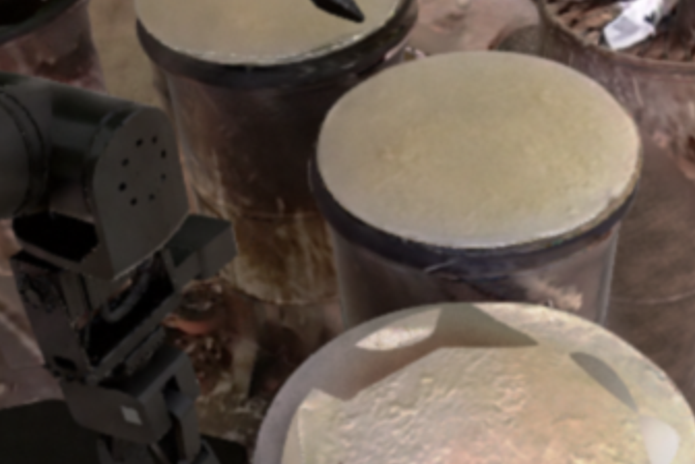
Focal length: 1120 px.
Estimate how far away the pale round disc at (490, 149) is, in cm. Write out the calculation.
Real span ≈ 39.0 cm
Endpoints: (316, 149), (638, 149)
Apparent span = 638 - 316 = 322 px
Distance from the camera = focal length × real span / apparent span = 1120 × 39.0 / 322 = 135.7 cm
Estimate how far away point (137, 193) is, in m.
0.663
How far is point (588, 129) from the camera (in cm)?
138.0
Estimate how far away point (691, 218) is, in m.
1.690
